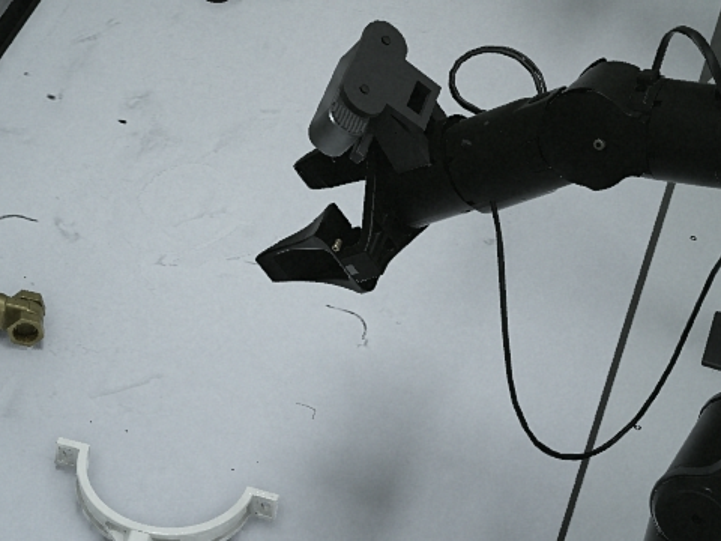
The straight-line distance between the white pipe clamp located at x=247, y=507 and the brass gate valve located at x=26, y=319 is twenty-one centimetres.
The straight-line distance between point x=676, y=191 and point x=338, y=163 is forty-seven centimetres.
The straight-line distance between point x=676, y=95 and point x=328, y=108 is nineteen centimetres.
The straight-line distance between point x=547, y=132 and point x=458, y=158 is six centimetres.
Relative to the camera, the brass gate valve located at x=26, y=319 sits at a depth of one hundred seventy-three centimetres.
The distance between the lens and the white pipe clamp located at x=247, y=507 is one hundred sixty-four centimetres.
